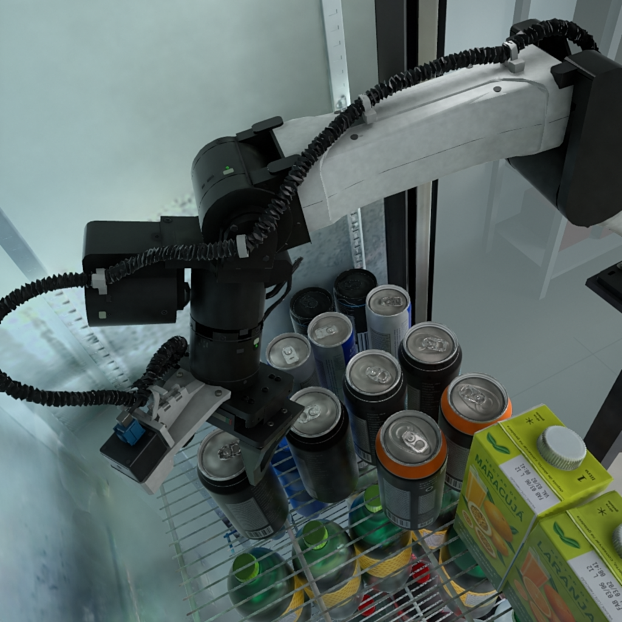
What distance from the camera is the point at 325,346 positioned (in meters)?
0.555

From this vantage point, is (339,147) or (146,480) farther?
(146,480)

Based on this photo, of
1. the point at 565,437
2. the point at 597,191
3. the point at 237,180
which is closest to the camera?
the point at 237,180

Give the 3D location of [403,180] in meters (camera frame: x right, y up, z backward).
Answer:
(0.060, 0.086, -0.329)

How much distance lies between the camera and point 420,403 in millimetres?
543

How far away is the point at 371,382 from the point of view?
493 mm

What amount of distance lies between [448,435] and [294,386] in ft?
0.576

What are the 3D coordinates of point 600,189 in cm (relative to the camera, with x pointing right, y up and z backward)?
(20.1, 8.5, -35.0)

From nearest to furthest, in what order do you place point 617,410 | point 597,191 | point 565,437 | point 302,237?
point 302,237, point 597,191, point 565,437, point 617,410

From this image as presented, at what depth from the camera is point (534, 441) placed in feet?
1.263

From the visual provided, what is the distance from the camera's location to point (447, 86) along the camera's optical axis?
0.316 meters

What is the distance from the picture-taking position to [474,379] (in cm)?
47.9

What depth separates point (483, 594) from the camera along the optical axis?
65.5 cm

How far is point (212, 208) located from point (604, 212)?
283mm

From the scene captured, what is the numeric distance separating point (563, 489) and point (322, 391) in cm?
22.3

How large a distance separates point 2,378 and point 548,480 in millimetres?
364

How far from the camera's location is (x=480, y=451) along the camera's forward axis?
38.9 centimetres

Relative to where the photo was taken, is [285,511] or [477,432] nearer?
[477,432]

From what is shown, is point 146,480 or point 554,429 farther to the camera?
point 554,429

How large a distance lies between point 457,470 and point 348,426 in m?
0.130

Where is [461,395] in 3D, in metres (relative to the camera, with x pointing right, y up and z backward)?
(0.140, -0.078, -0.469)

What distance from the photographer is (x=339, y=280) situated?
2.103ft

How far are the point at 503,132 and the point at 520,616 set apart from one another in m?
0.432
